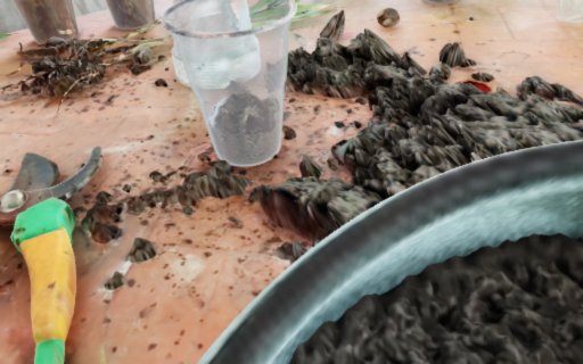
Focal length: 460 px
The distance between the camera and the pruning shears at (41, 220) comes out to 9.2 inches.
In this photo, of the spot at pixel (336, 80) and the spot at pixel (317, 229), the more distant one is the spot at pixel (336, 80).
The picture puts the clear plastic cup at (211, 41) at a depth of 8.8 inches.
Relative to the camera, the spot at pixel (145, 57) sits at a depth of 16.1 inches.
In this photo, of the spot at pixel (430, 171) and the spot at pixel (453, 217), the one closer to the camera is the spot at pixel (453, 217).
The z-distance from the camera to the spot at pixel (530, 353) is 5.1 inches.
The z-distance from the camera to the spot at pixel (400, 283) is 5.8 inches.
